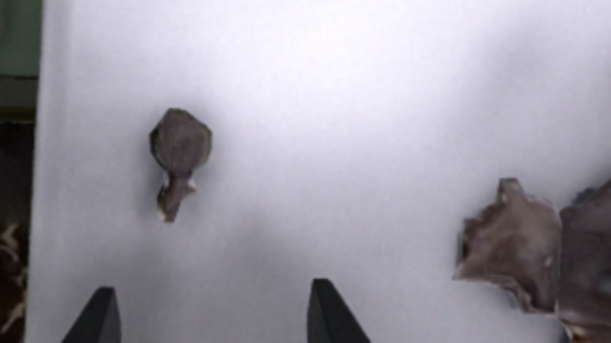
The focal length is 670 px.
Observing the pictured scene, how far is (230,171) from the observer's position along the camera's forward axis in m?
0.176

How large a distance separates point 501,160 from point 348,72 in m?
0.048

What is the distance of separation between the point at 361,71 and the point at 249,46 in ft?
0.095

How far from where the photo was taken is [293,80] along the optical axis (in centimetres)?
17.3

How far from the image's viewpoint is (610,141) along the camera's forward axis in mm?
189

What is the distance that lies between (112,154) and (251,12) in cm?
5.0

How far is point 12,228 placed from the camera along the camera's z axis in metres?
0.930

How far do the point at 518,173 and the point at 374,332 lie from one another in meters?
0.058

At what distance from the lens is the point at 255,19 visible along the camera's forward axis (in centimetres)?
16.8

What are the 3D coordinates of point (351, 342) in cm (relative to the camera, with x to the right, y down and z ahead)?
(0.7, 2.7, 10.6)

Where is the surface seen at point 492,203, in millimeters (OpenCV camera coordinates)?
(49, 9, 187)

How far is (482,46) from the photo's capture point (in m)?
0.178

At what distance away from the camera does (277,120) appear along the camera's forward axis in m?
0.174

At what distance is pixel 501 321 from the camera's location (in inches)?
7.79
